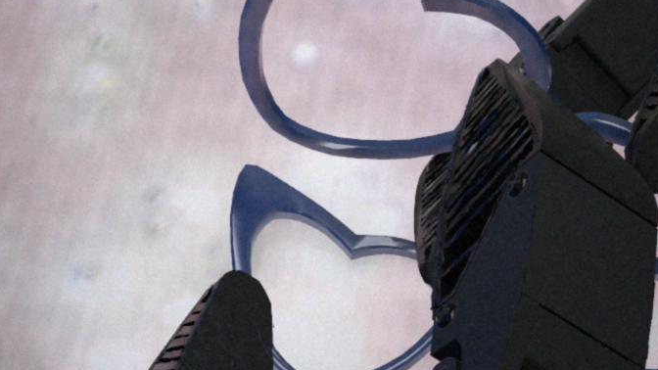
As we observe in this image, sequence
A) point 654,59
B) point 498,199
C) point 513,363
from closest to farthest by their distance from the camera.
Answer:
point 513,363 → point 498,199 → point 654,59

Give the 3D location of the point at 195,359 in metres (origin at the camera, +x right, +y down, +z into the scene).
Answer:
(-0.026, 0.034, 0.531)

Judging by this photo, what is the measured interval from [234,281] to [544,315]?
0.426 ft

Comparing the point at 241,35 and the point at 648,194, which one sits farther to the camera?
the point at 241,35

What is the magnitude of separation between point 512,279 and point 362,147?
0.459 ft

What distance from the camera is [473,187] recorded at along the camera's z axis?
46.1 cm

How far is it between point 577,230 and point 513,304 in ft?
0.073

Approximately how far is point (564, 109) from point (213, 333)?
0.093 m

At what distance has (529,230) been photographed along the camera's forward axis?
17.17 inches

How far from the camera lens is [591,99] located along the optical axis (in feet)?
2.076

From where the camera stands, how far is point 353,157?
1.870ft

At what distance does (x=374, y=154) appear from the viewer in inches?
22.38

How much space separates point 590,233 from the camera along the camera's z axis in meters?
0.445

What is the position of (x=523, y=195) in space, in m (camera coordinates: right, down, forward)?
(0.032, 0.002, 0.444)

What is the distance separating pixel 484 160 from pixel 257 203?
0.940 feet

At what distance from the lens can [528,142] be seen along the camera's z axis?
1.484 ft

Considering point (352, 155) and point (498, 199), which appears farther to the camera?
point (352, 155)

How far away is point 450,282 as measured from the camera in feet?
1.485

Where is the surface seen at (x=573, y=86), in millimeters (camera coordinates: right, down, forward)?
(57, -23, 631)

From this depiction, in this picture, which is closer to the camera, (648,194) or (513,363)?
(513,363)

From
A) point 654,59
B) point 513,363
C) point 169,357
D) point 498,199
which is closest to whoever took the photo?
point 513,363

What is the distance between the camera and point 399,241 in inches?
29.73
